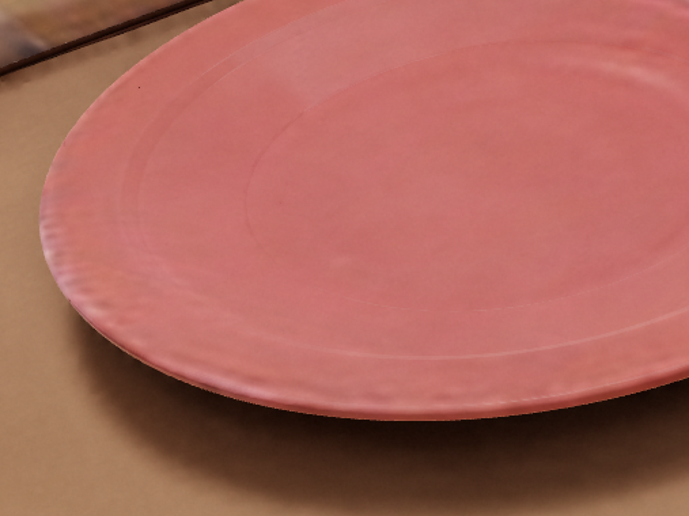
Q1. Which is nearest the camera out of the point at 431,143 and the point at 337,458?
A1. The point at 337,458, I think.

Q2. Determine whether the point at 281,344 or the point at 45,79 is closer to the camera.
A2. Pretty sure it's the point at 281,344.

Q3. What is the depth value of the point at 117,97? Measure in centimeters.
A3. I'd say 21.8 cm.

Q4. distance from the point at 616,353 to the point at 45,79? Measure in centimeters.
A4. roughly 11.3 cm

